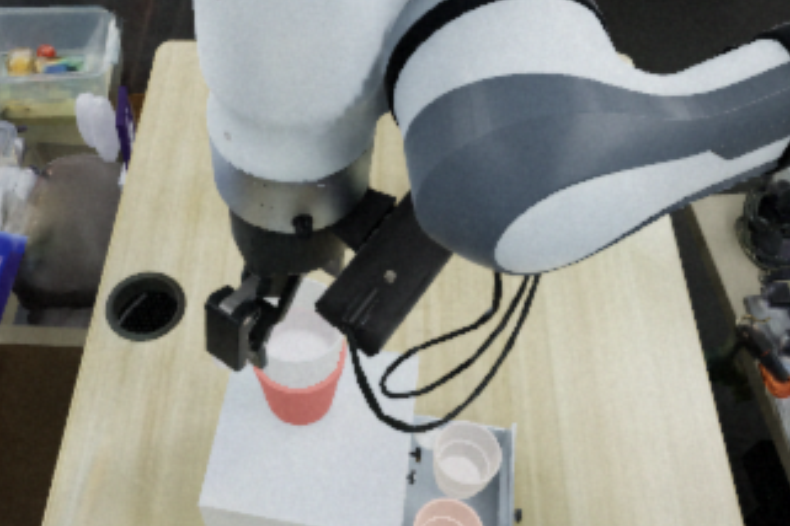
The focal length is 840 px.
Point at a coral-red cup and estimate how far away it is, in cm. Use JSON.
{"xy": [299, 404], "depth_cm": 65.9}
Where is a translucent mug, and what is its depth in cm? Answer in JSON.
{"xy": [481, 453], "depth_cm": 82.1}
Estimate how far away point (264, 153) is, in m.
0.40
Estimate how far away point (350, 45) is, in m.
0.35
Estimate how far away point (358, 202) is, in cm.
45.7
